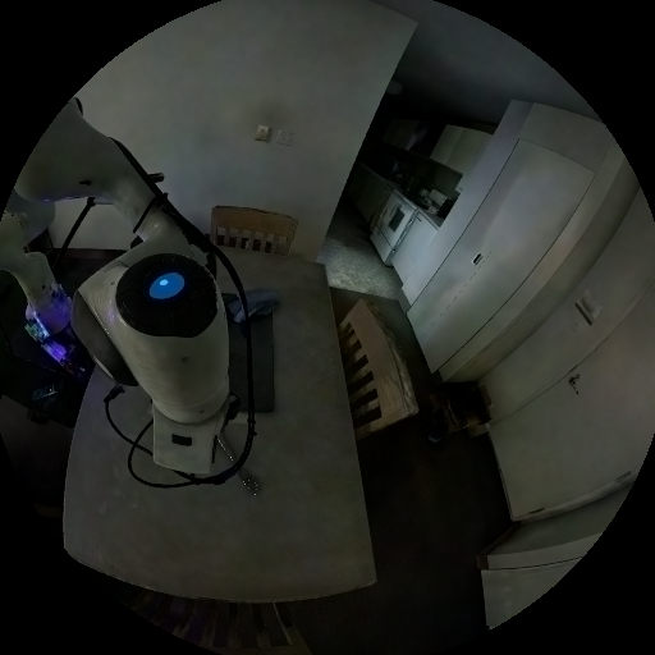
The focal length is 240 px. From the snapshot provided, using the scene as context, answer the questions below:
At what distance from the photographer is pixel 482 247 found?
149.0 cm

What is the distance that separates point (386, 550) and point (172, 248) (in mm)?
1600

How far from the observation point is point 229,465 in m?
0.442

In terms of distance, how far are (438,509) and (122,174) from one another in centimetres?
194.5

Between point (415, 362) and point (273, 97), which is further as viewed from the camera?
point (415, 362)

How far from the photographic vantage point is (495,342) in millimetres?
1406

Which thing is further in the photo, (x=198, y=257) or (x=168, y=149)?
(x=168, y=149)

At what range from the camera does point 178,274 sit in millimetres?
128

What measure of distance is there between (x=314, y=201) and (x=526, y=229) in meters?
1.565

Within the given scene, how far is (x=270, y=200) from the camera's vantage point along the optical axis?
1.571 meters

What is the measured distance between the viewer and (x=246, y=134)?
3.792ft

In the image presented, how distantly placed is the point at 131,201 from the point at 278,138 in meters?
1.543

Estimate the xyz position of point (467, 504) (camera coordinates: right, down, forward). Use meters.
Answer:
(1.030, 1.303, 1.180)

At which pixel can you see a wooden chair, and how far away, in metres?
(374, 338), 0.734 metres

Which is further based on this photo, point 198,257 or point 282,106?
point 282,106

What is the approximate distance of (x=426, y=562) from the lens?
0.852 m

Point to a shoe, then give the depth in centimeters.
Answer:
(434, 431), 148.9 centimeters

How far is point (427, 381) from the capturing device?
6.166 ft

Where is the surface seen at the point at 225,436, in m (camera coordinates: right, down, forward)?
(-0.240, 0.258, 0.482)
